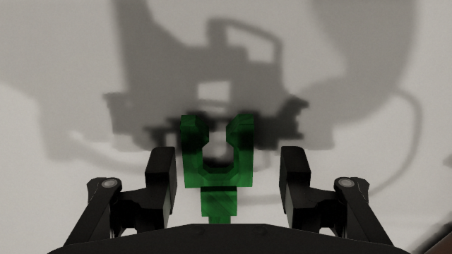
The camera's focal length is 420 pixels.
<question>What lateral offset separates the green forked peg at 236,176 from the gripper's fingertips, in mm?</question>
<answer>Estimate: 3 millimeters right.</answer>
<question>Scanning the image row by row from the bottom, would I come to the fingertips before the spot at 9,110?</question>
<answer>Yes.</answer>
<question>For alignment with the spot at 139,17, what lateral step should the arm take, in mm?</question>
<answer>31 millimeters left, more or less.</answer>
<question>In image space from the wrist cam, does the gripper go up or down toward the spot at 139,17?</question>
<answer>Looks like up.</answer>
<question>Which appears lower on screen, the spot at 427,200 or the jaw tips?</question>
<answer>In the photo, the spot at 427,200 appears lower than the jaw tips.</answer>
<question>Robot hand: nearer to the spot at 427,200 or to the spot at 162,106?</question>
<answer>It's the spot at 162,106 that's closer.</answer>
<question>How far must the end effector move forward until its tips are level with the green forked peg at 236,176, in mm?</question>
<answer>8 millimeters more.</answer>
